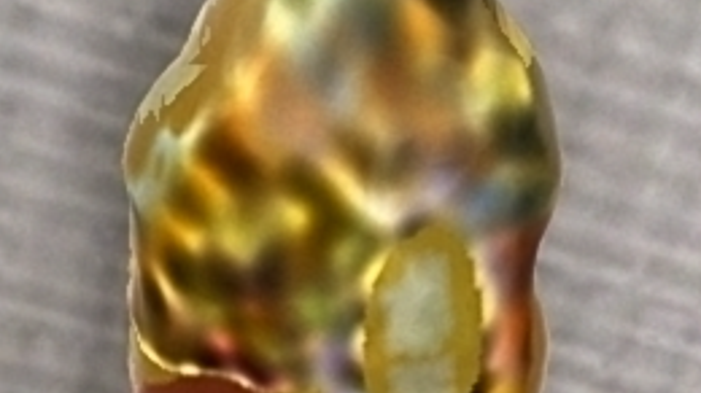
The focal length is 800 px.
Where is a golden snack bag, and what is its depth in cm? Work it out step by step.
Position in the image: (279, 283)
Endpoints: (130, 340), (550, 340)
Apparent size = 550 - 130 = 420 px
Physical size ≈ 4.5 cm
Distance = focal length · physical size / apparent size = 800 · 4.5 / 420 = 8.6 cm
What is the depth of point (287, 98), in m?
0.076
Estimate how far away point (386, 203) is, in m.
0.077
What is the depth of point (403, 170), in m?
0.077
